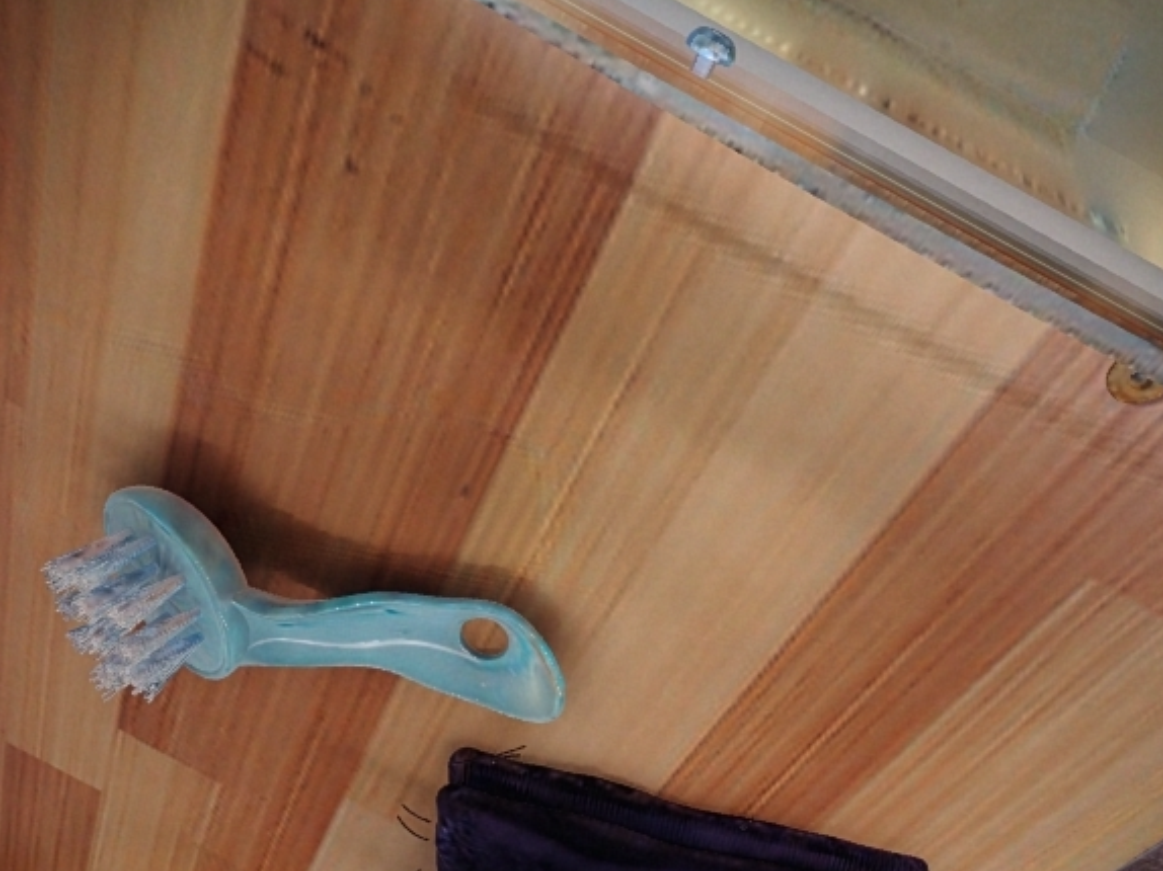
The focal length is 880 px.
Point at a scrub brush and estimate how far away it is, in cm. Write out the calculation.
Position in the image: (140, 523)
Endpoints: (52, 590), (516, 612)
Apparent size = sqrt((516 - 52)**2 + (612 - 590)**2) = 465 px
True size ~ 8.6 cm
Depth = focal length * true size / apparent size = 880 * 8.6 / 465 = 16.3 cm
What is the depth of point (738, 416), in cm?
13.6
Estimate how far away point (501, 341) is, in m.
0.14
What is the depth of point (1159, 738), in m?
0.15
